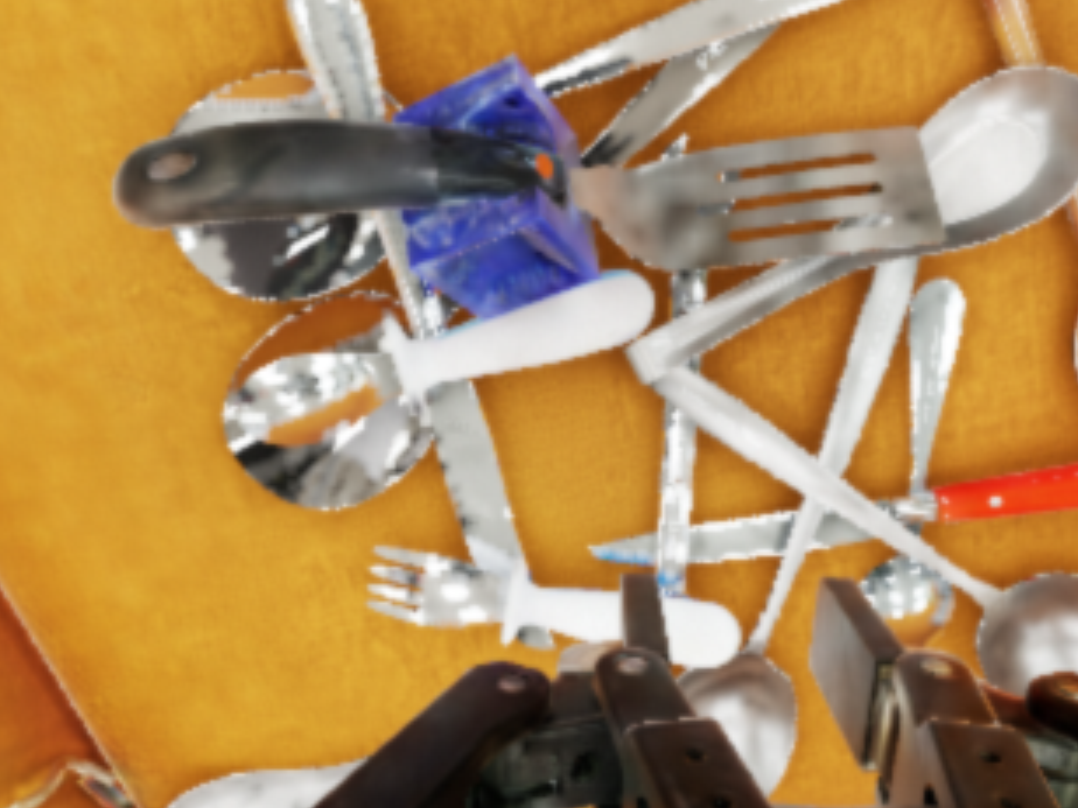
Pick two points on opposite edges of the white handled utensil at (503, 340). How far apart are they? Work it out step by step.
True size ≈ 13.2 cm
Endpoints: (234, 412), (654, 300)
Size in the image = √((654 - 234)² + (412 - 300)²) = 435 px
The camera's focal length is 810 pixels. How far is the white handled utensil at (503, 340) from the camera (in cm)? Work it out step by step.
Depth = focal length × true size / size in the image = 810 × 13.2 / 435 = 24.6 cm
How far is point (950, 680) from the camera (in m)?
0.122
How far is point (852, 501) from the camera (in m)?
0.281
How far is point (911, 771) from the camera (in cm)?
11.1
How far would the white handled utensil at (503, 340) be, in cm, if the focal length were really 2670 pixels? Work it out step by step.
Depth = focal length × true size / size in the image = 2670 × 13.2 / 435 = 81.0 cm
